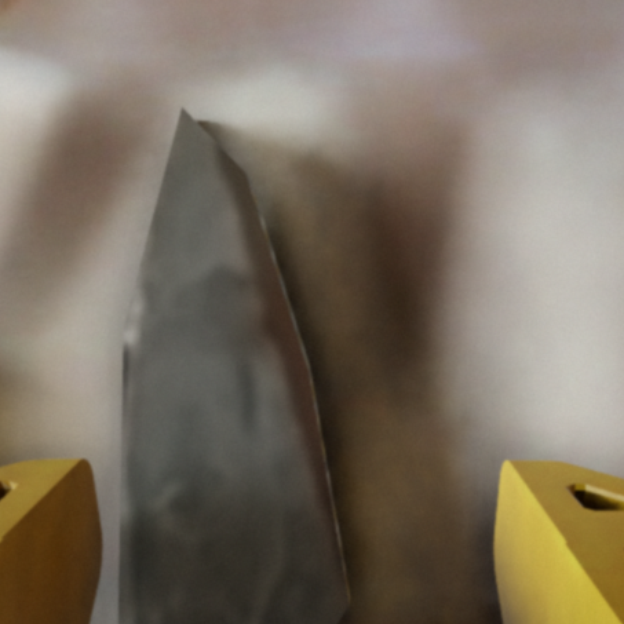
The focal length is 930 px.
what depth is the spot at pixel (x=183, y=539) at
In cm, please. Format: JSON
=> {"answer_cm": 9.8}
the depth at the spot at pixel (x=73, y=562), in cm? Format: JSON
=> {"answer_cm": 8.8}
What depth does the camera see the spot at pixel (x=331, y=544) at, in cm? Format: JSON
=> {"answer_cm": 9.7}
